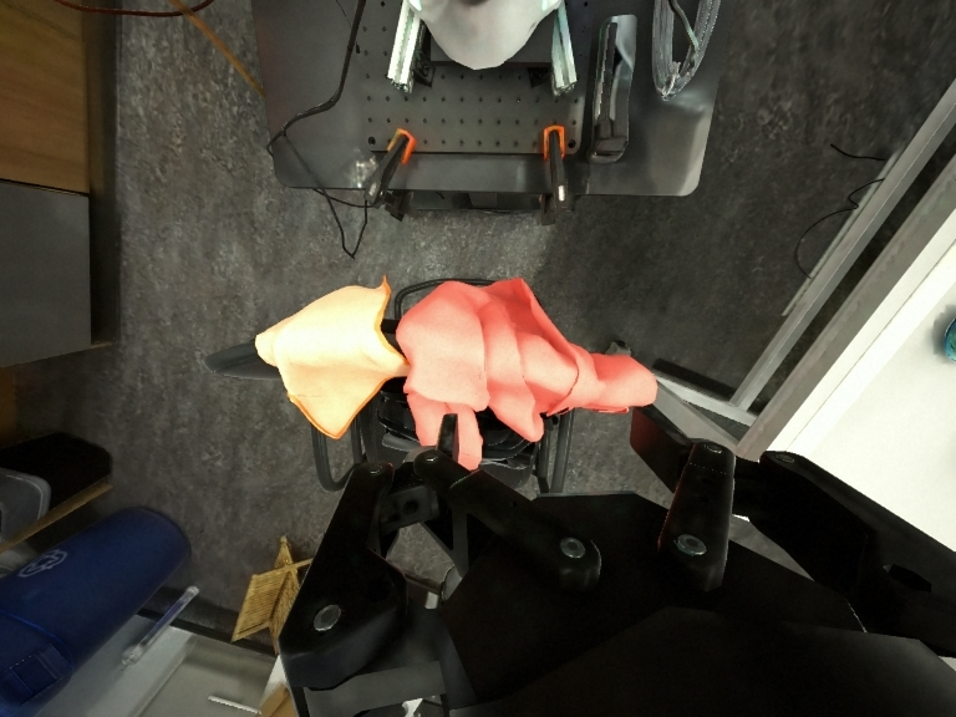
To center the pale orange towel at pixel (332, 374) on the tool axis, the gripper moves 22 cm left and 4 cm down.
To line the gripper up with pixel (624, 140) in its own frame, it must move 24 cm up.
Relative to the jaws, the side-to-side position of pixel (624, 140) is 15 cm right.
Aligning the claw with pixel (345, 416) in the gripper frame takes 21 cm left and 10 cm down.
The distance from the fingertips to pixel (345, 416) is 32 cm.
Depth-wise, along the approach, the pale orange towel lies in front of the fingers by 22 cm.
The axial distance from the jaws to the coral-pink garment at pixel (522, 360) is 15 cm.
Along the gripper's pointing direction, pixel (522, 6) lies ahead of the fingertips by 26 cm.
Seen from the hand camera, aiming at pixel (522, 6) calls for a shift up.
